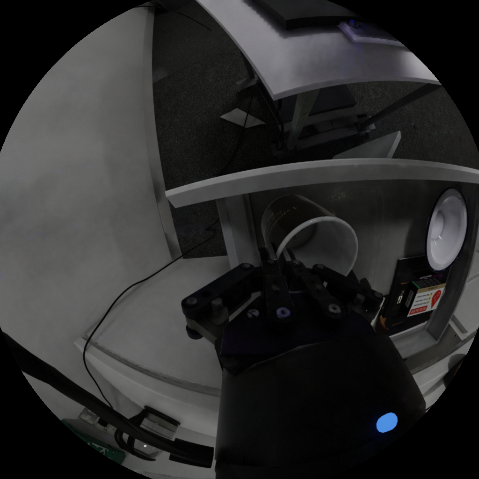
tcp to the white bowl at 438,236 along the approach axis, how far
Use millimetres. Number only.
43
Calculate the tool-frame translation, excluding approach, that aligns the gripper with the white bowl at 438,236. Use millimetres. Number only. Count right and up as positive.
[+391, +6]
